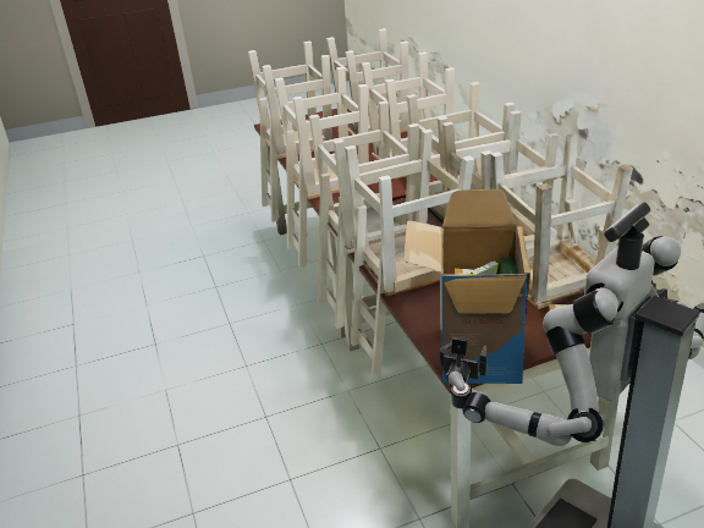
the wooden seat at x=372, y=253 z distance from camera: 2.99 metres
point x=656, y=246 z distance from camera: 1.92 metres
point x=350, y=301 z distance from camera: 3.61 metres
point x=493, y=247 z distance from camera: 2.42 metres
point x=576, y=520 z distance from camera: 2.55 metres
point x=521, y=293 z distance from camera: 2.17 metres
